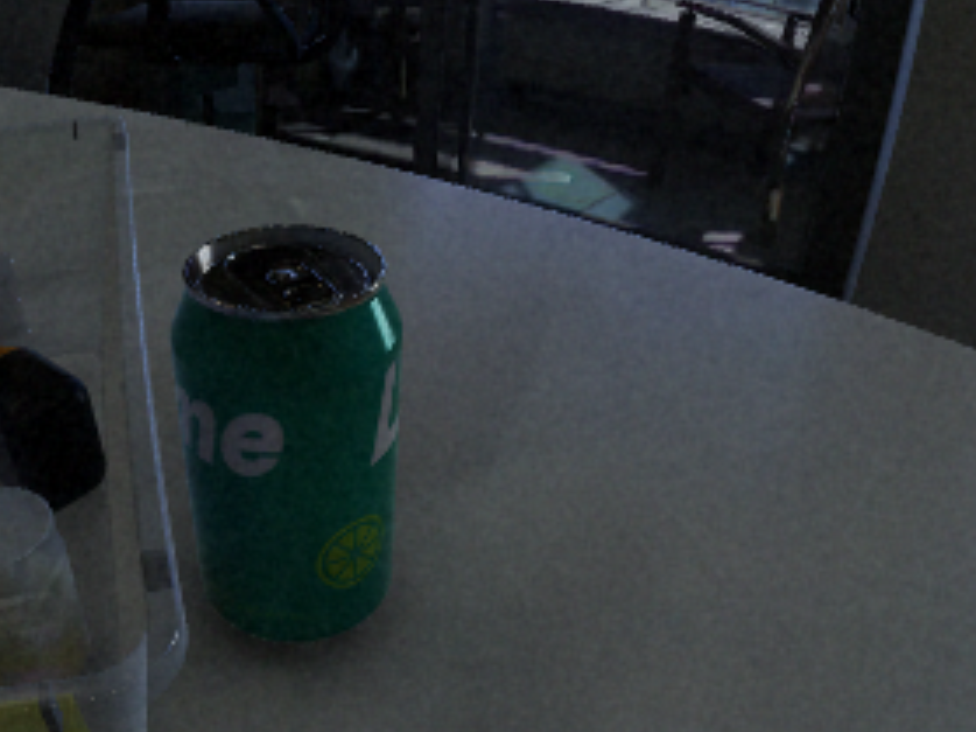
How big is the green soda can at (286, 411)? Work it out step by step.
Physical span ≈ 12.5 cm
Edge pixels: (286, 225), (286, 640)
Span in the image = 640 - 225 = 415 px
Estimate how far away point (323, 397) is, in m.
0.223
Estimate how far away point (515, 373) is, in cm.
42.7
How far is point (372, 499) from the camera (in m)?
0.254
